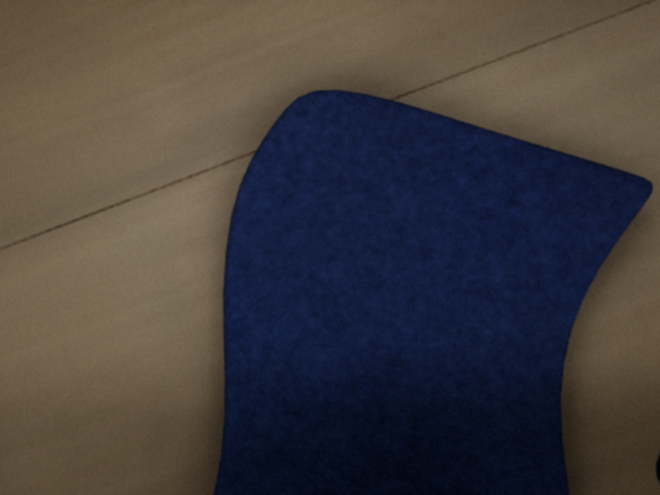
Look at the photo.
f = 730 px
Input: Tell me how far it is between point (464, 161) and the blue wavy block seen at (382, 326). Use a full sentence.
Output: From point (464, 161) to the blue wavy block seen at (382, 326) it is 3.5cm.
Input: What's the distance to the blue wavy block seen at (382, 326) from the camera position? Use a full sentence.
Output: Along the camera's viewing axis, the blue wavy block seen at (382, 326) is 13.8cm out.
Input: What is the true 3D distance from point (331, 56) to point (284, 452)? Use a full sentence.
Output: Between point (331, 56) and point (284, 452), the distance is 8.5cm.
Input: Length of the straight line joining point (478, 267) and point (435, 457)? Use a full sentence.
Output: As the crow flies, point (478, 267) to point (435, 457) is 3.6cm.
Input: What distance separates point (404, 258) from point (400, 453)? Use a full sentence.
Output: The distance of point (404, 258) from point (400, 453) is about 3.6cm.
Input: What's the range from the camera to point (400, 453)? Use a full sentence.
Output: Relative to the camera, point (400, 453) sits at a depth of 13.5cm.
